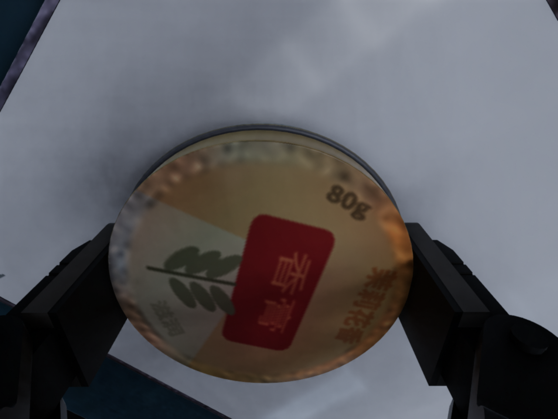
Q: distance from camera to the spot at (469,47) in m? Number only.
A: 0.095
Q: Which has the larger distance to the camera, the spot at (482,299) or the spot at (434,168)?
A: spot at (434,168)
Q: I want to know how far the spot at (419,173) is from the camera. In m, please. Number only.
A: 0.113
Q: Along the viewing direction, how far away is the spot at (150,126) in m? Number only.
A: 0.104
